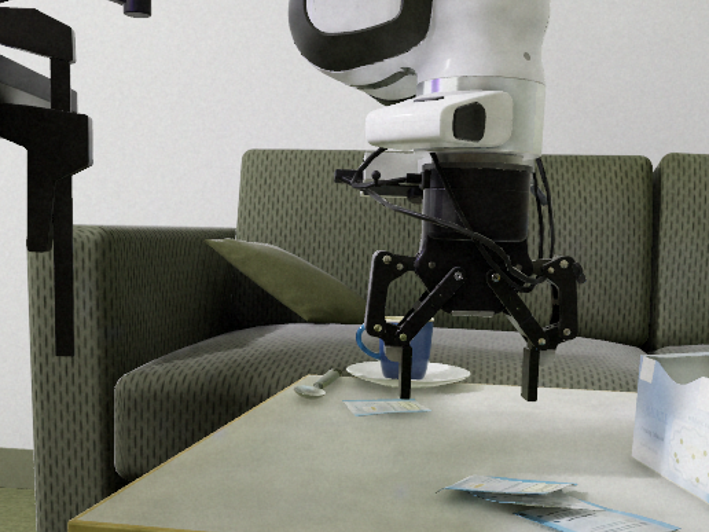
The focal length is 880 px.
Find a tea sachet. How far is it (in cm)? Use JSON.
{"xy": [495, 487], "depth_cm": 57.9}
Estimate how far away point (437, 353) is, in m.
1.23
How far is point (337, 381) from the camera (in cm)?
101.6
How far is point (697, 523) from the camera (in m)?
0.54
